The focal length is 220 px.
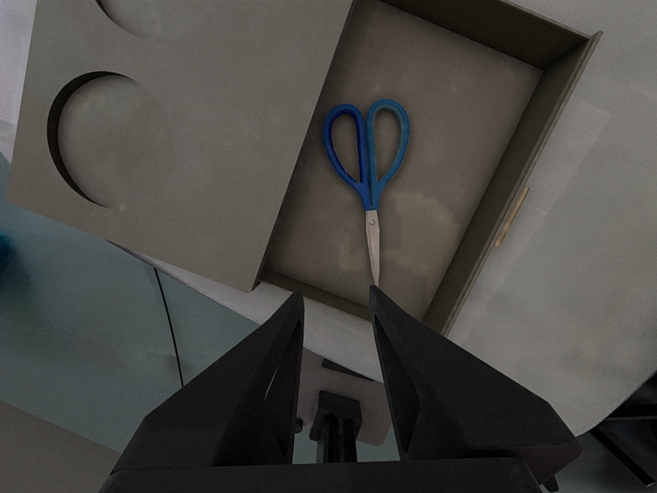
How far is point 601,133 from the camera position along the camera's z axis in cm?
17.4

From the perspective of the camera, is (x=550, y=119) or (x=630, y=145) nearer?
(x=550, y=119)

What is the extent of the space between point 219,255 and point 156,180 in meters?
0.064

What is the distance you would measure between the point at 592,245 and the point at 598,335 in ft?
0.279

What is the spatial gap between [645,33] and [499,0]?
0.449 feet

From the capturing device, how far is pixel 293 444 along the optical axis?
0.275ft

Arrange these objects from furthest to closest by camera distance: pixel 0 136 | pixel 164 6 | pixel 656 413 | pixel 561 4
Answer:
pixel 656 413
pixel 0 136
pixel 561 4
pixel 164 6

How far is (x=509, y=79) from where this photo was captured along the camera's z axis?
166mm

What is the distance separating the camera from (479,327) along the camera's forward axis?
20.1 cm

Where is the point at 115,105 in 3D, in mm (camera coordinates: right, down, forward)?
(-139, -92, 141)

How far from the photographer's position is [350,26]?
0.537ft

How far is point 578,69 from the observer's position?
13.7 centimetres

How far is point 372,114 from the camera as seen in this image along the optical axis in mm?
167

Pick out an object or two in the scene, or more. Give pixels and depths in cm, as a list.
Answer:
- scissors (365, 197): 17.6 cm

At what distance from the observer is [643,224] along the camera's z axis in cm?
18.3

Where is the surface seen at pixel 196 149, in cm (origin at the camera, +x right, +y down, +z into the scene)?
(-8.6, -6.3, 14.0)

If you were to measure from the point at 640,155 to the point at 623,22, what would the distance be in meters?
0.101

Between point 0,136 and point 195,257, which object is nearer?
point 195,257
